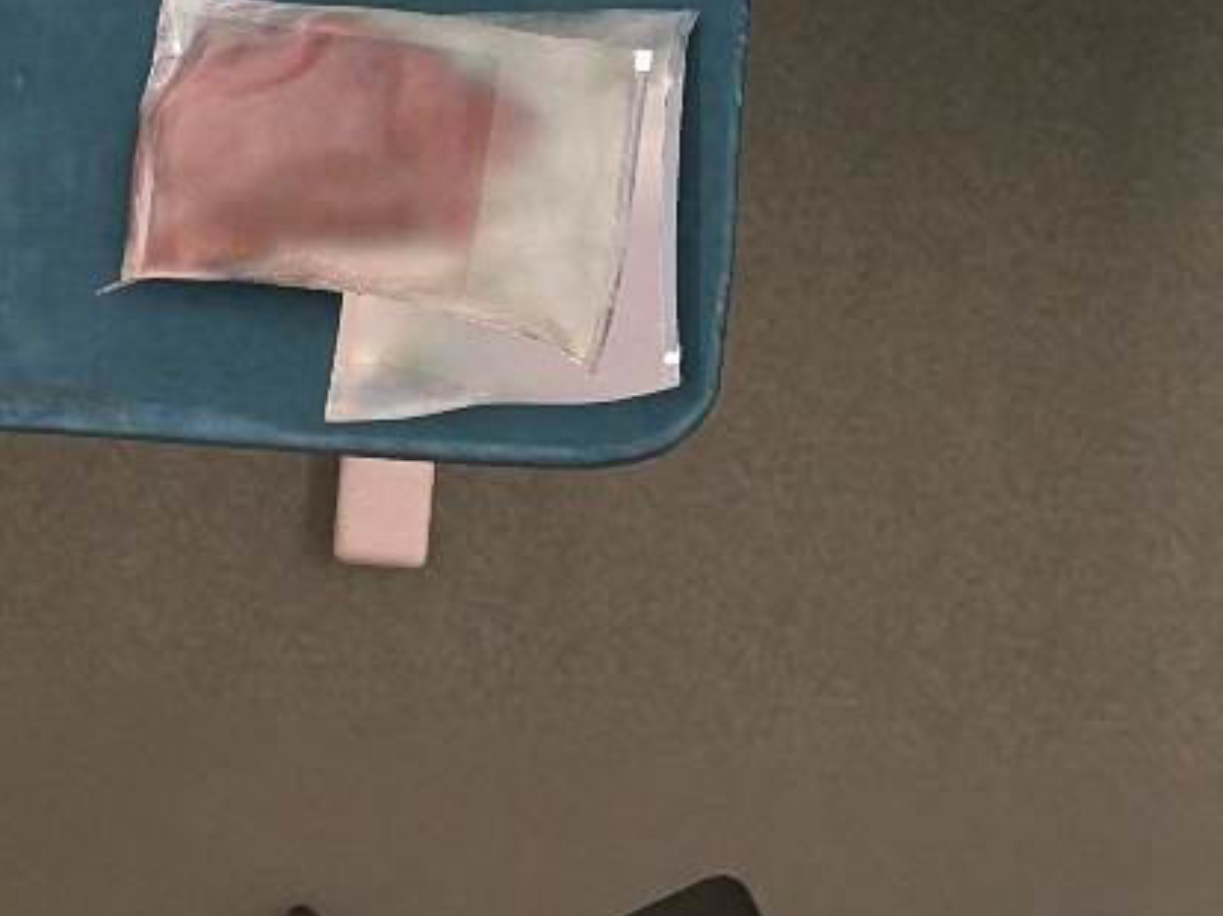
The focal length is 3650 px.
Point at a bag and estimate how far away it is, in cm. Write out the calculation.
Position in the image: (243, 158)
Endpoints: (137, 130), (631, 213)
Apparent size = √((631 - 137)² + (213 - 130)²) = 501 px
Physical size ≈ 27.9 cm
Depth = focal length × physical size / apparent size = 3650 × 27.9 / 501 = 203.3 cm
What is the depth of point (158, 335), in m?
2.024
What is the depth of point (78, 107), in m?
2.046
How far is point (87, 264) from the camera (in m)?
2.032
